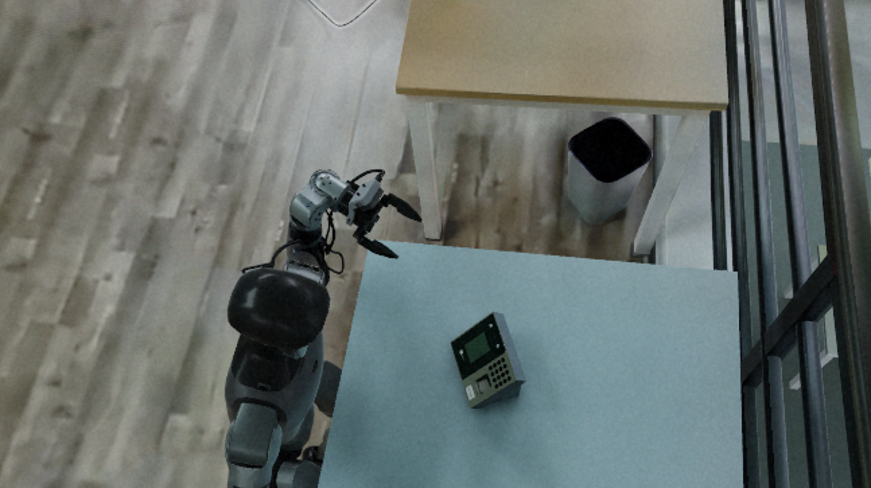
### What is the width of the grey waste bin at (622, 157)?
about 0.31m

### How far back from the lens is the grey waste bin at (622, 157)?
about 2.43m

